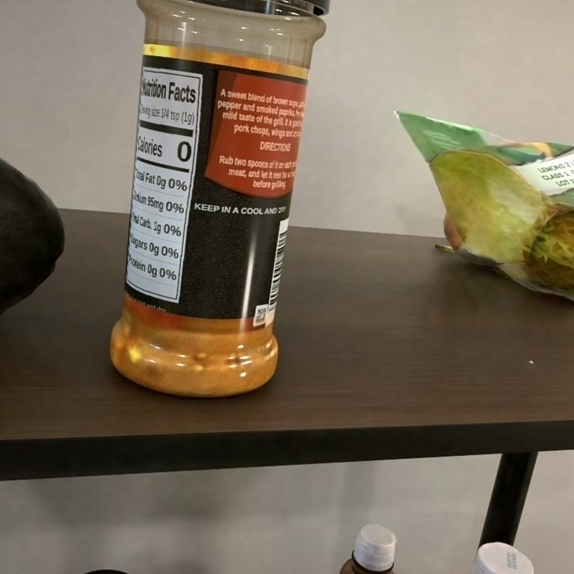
Given the spice bottle at pixel (244, 113) and the point at (318, 500), the farther one from the lens is the point at (318, 500).
Given the point at (158, 275) and the point at (377, 89), the farther one from the lens is the point at (377, 89).
Given the point at (357, 413) and the point at (75, 539), the farther one from the lens is the point at (75, 539).
Given the point at (270, 398) and the point at (458, 118), the farther one from the lens is the point at (458, 118).
Taking depth into account, the point at (318, 500) and the spice bottle at pixel (244, 113) are 59.9 cm apart.
In the real scene, the point at (158, 275) and the point at (270, 398) are separated by 5.3 cm, point to point.
